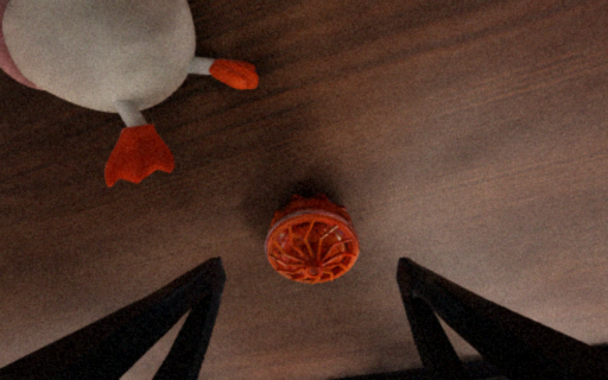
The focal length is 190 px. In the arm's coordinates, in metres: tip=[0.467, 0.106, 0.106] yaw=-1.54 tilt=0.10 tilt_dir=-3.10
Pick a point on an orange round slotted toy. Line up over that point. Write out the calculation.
Orange round slotted toy: at (322, 227)
Going straight down, the gripper lands at: (309, 248)
Error right in the image ≈ 0.006 m
Error up in the image ≈ 0.014 m
Image right, in the arm's axes = (cos(yaw), sin(yaw)) = (cos(-1.54), sin(-1.54)) = (0.031, -1.000)
Image up, in the arm's axes = (-sin(yaw), cos(yaw)) = (1.000, 0.031)
Move = error right × image right + error up × image up = 0.006 × (0.031, -1.000) + 0.014 × (1.000, 0.031) = (0.014, -0.006) m
Goal = tip + move = (0.467, 0.106) + (0.014, -0.006) = (0.481, 0.100) m
Length of the move = √(0.014² + (-0.006)²) = 0.015 m
Already lined up (within 0.02 m)? 0.015 < 0.02, so yes
